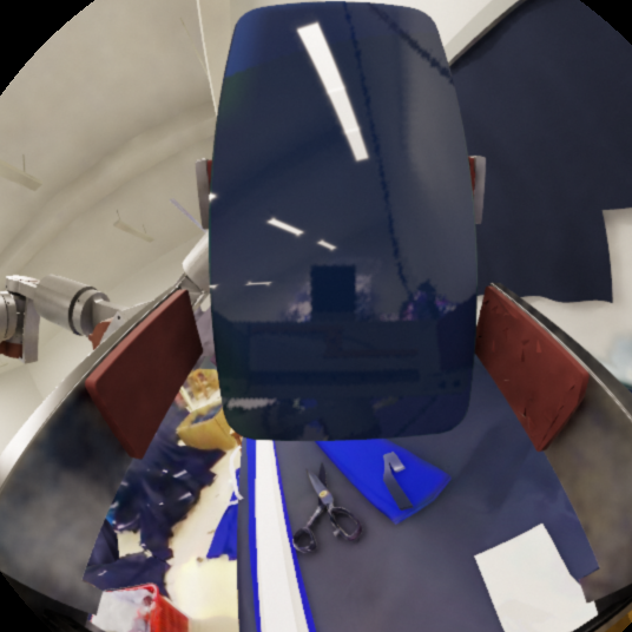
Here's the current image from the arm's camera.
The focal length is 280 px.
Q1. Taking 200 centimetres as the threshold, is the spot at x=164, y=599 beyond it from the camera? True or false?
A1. false

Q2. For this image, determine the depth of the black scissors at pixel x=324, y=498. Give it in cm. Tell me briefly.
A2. Approximately 45.3 centimetres.

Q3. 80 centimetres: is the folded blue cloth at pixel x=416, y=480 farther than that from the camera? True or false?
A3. false

